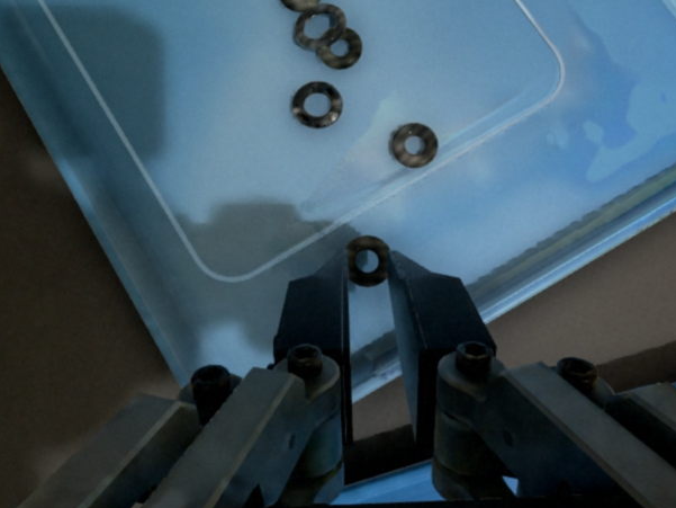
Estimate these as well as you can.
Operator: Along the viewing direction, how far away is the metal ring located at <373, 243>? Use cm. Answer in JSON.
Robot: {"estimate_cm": 13.4}
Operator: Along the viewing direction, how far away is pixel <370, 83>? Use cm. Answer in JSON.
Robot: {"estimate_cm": 15.6}
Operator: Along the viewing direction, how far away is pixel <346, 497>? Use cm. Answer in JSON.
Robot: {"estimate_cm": 12.7}
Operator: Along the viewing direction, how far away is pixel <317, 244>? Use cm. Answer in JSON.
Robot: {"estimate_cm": 14.9}
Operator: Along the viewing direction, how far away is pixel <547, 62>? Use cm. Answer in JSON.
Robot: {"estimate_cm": 15.5}
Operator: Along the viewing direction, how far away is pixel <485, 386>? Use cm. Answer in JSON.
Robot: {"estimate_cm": 6.5}
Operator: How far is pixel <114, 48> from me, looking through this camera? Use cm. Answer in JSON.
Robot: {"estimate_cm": 16.1}
